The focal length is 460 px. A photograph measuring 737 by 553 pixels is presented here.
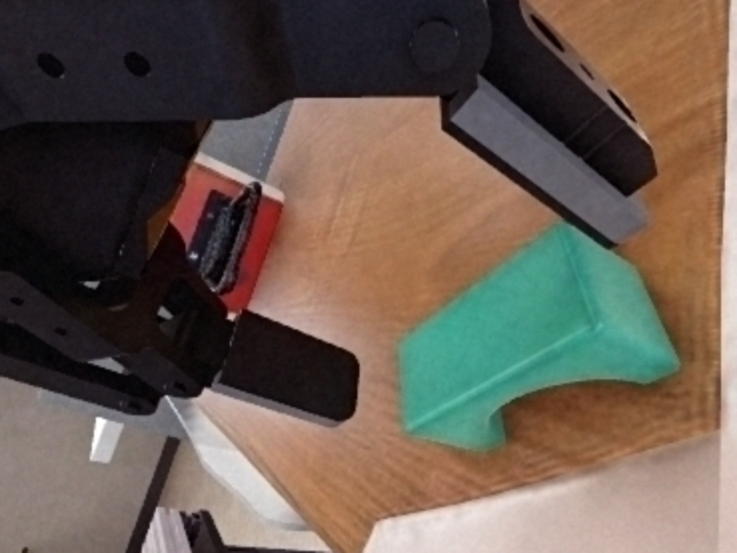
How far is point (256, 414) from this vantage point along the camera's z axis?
31.0cm

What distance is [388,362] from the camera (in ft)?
0.629

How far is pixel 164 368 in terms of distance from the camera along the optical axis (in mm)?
105

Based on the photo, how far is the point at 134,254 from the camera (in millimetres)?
81

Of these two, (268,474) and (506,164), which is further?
(268,474)

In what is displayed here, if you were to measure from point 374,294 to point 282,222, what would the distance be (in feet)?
0.770

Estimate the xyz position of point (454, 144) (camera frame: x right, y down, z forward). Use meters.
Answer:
(0.041, -0.058, 0.211)

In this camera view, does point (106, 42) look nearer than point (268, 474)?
Yes

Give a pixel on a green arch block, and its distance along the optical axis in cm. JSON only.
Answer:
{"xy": [556, 288], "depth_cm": 9.1}

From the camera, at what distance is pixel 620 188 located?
2.62 inches

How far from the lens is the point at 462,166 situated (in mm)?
198

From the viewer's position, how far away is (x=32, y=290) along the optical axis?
0.079 m

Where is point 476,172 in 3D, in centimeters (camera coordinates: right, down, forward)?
(4.6, -4.1, 18.7)

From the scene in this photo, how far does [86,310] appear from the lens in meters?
0.086

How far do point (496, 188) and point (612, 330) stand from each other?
10.0 cm

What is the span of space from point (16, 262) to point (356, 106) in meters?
0.320

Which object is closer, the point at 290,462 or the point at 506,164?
the point at 506,164
